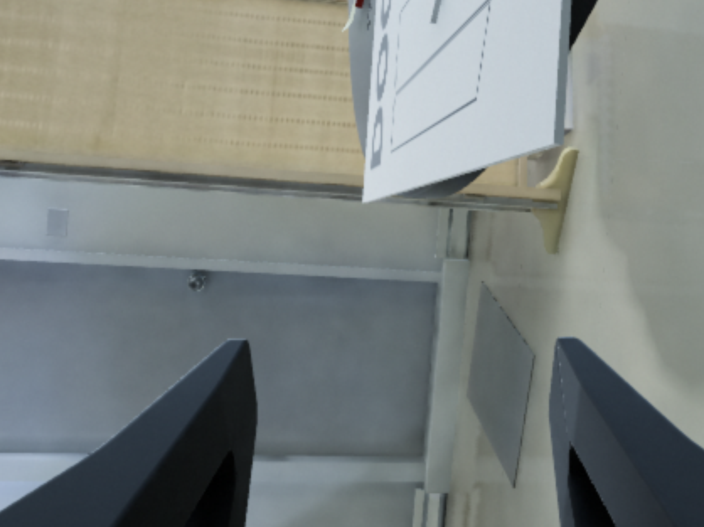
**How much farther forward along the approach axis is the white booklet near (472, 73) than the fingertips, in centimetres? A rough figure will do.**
Still 13 cm.

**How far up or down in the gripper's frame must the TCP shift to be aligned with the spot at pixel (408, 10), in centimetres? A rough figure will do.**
It's 3 cm down.

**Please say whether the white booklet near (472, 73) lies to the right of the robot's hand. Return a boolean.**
true

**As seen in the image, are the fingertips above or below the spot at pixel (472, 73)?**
The fingertips appear below the spot at pixel (472, 73) in the image.

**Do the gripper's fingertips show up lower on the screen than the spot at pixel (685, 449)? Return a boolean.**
False.

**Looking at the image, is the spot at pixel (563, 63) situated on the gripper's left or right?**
Right for the spot at pixel (563, 63).

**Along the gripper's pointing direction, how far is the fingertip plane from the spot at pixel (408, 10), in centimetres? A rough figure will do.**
25 cm forward.

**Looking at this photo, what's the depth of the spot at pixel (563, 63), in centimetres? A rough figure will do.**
I'd estimate 16 cm.

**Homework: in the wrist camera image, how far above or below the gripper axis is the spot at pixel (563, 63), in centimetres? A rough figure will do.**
That's 2 cm up, gripper frame.

